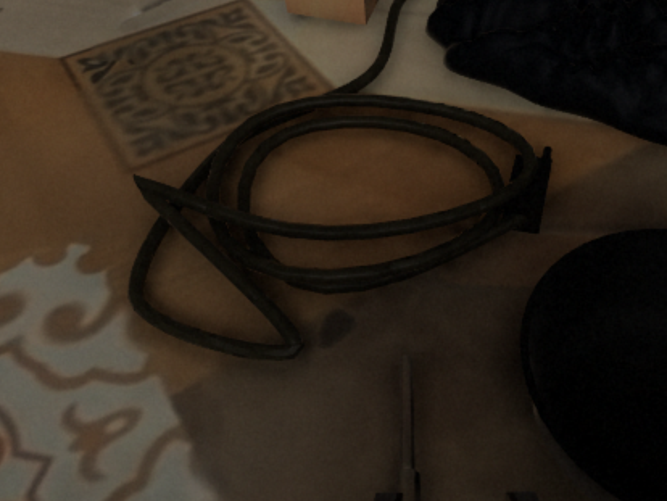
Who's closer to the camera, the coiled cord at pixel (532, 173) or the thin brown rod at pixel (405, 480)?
the thin brown rod
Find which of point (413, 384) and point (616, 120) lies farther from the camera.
point (616, 120)
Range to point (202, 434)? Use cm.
roughly 21.4 cm
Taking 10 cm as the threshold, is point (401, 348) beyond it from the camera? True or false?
true
